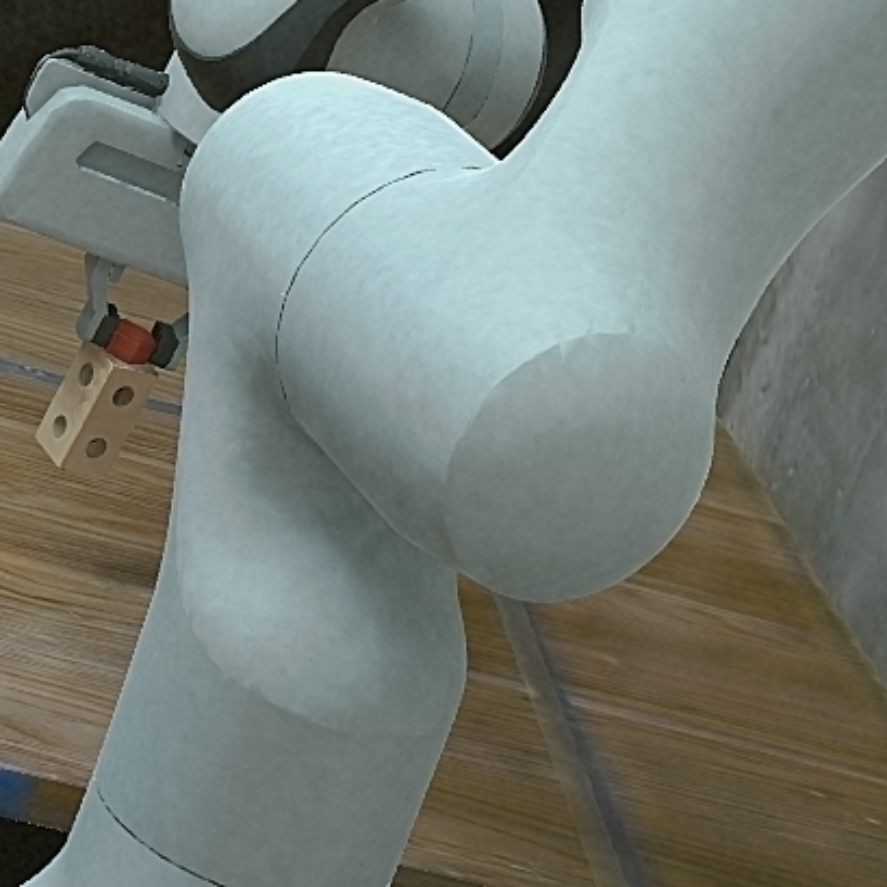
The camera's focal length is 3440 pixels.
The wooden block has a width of 4 centimeters.
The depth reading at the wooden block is 168 centimeters.
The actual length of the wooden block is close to 6 centimeters.
